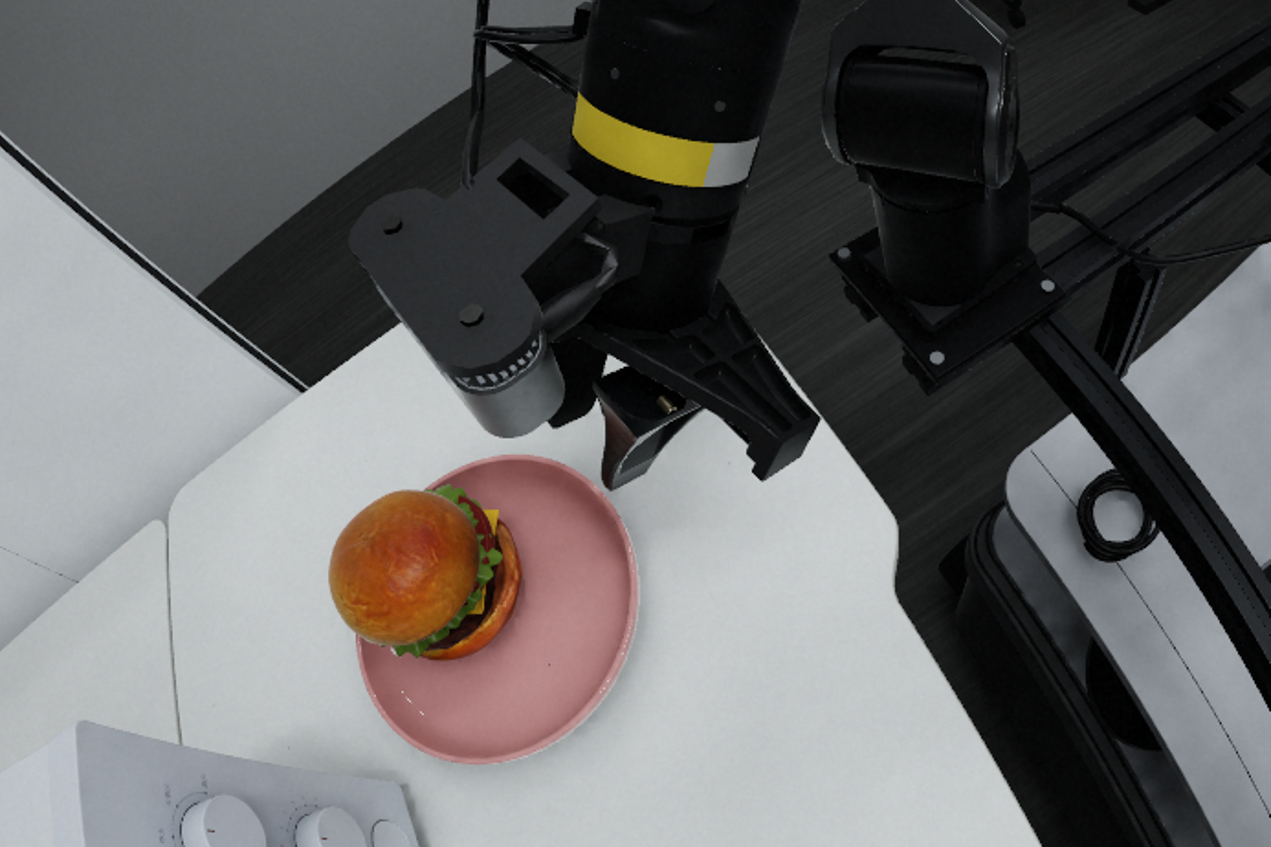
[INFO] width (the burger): 12 cm
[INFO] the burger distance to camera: 39 cm
